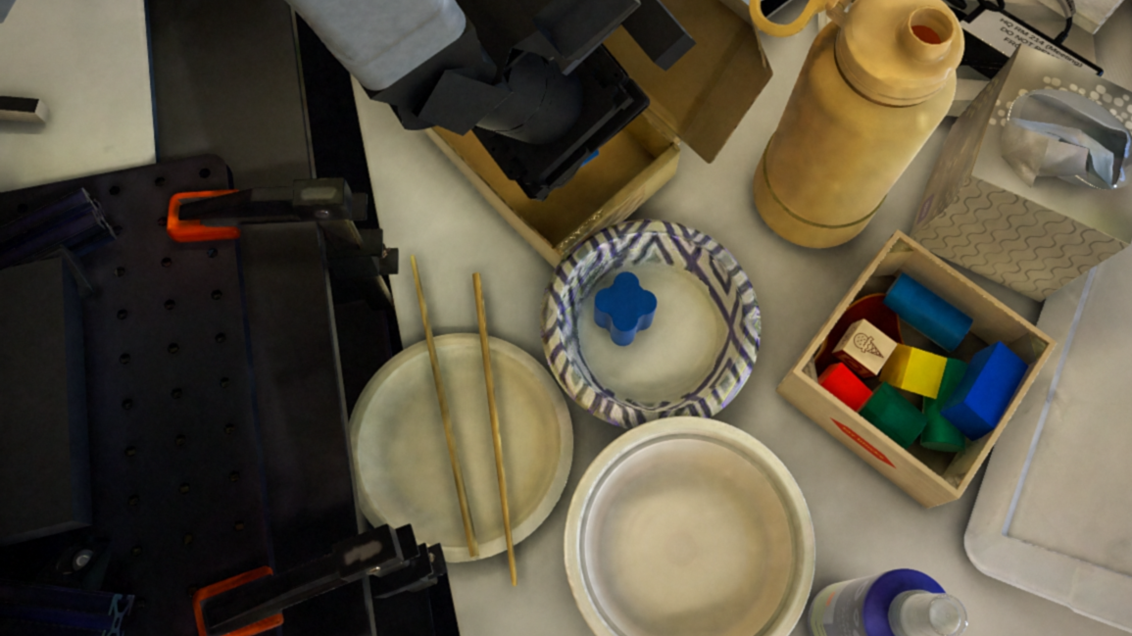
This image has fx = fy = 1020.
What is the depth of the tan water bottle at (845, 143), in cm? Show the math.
Physical size ~ 8.6 cm
Opposite edges: (782, 115), (904, 170)
Size in the image = sqrt((904 - 782)**2 + (170 - 115)**2) = 134 px
Distance from the camera = focal length * physical size / size in the image = 1020 * 8.6 / 134 = 65.5 cm
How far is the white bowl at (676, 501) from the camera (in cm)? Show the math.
Physical size ~ 15.5 cm
Opposite edges: (563, 538), (814, 538)
Size in the image = 814 - 563 = 251 px
Distance from the camera = focal length * physical size / size in the image = 1020 * 15.5 / 251 = 63.0 cm
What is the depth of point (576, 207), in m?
0.769
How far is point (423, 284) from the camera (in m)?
0.742
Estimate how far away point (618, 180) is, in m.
0.780
